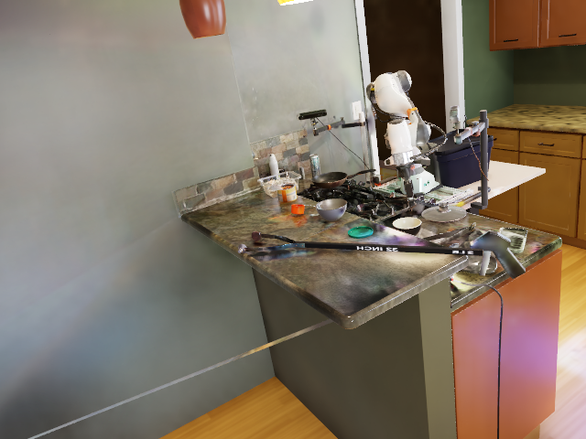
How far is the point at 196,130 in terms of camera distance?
2.110 meters

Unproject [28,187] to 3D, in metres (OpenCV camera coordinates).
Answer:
(-1.016, -0.122, 1.821)

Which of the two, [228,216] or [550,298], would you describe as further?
[228,216]

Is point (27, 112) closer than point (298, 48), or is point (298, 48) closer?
point (27, 112)

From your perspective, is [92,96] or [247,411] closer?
[92,96]

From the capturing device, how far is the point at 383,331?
5.170 feet

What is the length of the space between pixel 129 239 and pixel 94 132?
476 millimetres

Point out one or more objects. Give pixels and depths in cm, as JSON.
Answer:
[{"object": "frying pan", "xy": [333, 177], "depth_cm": 267.8}, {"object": "grate", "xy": [356, 209], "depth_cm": 226.6}, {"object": "glass pan lid", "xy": [452, 214], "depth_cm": 205.6}]

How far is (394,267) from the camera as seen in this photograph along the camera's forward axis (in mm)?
1402

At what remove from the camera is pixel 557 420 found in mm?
2105

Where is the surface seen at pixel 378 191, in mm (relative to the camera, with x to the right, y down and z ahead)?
(459, -150, 2539)

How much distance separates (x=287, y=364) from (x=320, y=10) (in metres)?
2.082

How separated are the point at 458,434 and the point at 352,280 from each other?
0.751 metres

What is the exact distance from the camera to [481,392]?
1.660m

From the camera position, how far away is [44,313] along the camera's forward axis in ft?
6.422

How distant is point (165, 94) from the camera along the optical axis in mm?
2004

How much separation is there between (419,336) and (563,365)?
1458 millimetres

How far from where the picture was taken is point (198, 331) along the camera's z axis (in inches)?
92.68
